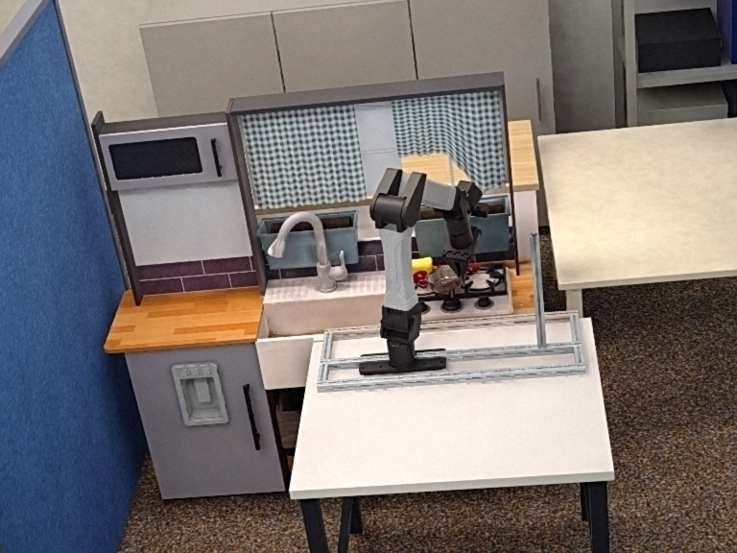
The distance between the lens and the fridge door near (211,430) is 3.56 metres.
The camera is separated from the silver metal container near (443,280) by 3.41 metres.
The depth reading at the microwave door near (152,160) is 3.37 metres.
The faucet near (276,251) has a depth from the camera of 3.41 metres.
